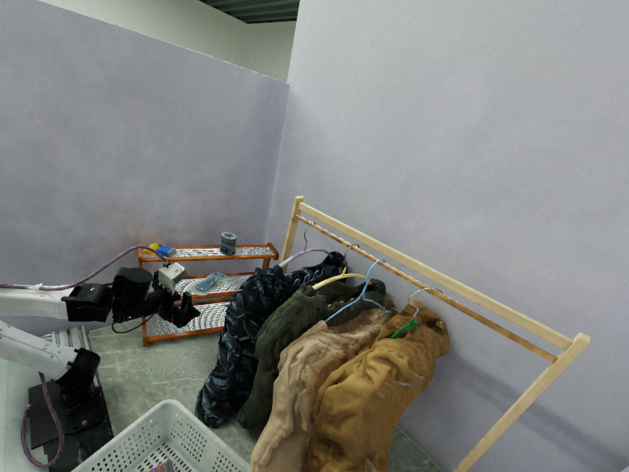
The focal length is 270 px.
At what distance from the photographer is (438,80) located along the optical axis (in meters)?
0.723

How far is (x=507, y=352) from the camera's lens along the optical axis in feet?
2.126

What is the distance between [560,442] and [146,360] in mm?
1092

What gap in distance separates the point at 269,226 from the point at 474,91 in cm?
87.8

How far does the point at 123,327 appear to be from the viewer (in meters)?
0.904

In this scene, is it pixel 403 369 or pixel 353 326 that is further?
pixel 353 326

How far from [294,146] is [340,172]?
264 mm

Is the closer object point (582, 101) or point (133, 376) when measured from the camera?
point (582, 101)

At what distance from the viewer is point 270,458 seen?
47.6cm

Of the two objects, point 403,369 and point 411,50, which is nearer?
point 403,369

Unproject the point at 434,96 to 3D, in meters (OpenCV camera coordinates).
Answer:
(0.283, -0.329, 0.731)

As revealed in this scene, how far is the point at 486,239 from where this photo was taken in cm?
66.8

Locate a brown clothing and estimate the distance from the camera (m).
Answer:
(334, 457), 0.476 m

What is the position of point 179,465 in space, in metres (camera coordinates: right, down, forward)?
(-0.327, 0.555, 0.582)

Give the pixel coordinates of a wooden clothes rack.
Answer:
[533, 391]

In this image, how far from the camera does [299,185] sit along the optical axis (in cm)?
111.7

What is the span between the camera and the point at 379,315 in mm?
734

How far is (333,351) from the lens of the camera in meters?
0.556

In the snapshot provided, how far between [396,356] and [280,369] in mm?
229
